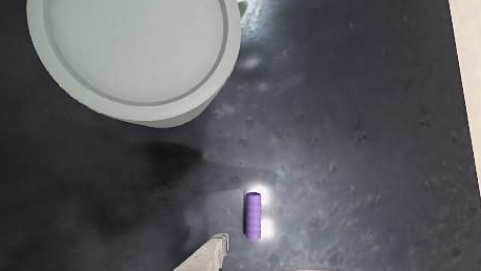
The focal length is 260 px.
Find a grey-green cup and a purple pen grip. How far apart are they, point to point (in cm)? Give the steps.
Grey-green cup: at (107, 35), depth: about 11.0 cm
Purple pen grip: at (255, 220), depth: about 21.0 cm
Difference across the image: about 12.7 cm
Depth difference = 21.0 - 11.0 = 10.0 cm
Total distance = sqrt(difference across the image^2 + depth difference^2) = sqrt(12.7^2 + 10.0^2) = 16.2 cm
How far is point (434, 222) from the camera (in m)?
0.261
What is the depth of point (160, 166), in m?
0.207
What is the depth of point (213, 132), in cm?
21.5
